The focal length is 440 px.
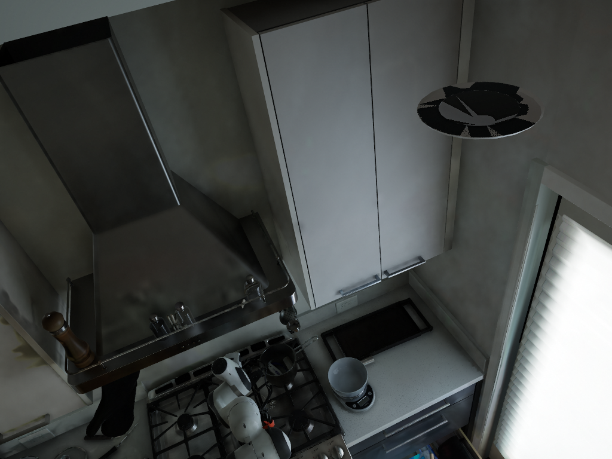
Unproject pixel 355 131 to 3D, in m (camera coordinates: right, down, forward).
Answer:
(0.154, -0.302, 1.374)

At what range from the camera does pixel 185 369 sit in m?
2.193

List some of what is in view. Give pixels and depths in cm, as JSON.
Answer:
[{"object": "cabinet door", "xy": [330, 132], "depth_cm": 134.1}, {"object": "black tray", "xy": [357, 342], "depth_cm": 220.7}, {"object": "drawer", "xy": [419, 439], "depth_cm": 221.6}, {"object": "grey bowl", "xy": [346, 380], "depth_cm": 203.1}, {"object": "metal pot", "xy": [274, 351], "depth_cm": 213.5}]

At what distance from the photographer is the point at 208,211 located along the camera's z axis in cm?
156.0

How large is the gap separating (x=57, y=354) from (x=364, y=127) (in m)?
1.248

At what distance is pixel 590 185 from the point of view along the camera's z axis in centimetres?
113.7

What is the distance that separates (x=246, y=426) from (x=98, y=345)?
534 mm

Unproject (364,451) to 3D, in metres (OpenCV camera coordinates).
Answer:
(0.270, 1.020, 2.042)

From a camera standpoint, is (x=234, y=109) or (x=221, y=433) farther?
(x=221, y=433)

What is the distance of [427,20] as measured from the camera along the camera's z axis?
1.253m

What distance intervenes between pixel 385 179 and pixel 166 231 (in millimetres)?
747

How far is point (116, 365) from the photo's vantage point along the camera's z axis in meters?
1.347

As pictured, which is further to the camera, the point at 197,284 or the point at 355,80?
the point at 197,284

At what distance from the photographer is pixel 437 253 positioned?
1.899 meters

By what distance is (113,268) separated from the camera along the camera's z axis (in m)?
1.364

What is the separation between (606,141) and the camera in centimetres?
104.8

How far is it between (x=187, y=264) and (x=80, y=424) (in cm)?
126.2

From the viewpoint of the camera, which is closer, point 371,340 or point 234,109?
point 234,109
